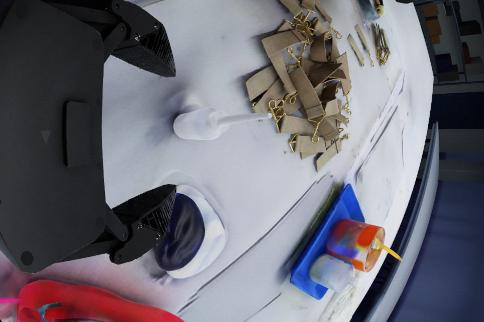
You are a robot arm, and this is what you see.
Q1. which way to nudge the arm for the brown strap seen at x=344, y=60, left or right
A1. right

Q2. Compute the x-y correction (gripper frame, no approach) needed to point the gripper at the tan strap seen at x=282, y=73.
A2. right 98 mm, up 101 mm

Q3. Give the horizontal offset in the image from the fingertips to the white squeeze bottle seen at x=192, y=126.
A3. right 3 mm

